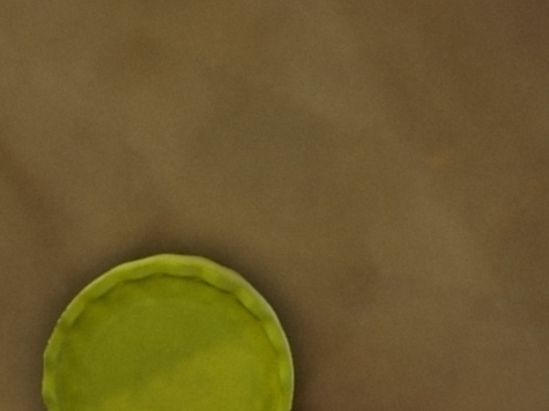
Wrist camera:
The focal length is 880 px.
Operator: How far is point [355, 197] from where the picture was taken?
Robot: The estimated depth of point [355, 197] from the camera is 12.5 centimeters.
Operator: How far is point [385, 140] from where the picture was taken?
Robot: The estimated depth of point [385, 140] from the camera is 12.4 centimeters.
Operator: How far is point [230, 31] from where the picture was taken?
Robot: The estimated depth of point [230, 31] from the camera is 12.2 centimeters.
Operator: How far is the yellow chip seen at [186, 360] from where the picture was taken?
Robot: The estimated depth of the yellow chip seen at [186, 360] from the camera is 11.2 centimeters.
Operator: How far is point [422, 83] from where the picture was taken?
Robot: The estimated depth of point [422, 83] from the camera is 12.3 centimeters.
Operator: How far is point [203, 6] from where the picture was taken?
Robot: The estimated depth of point [203, 6] from the camera is 12.2 centimeters.
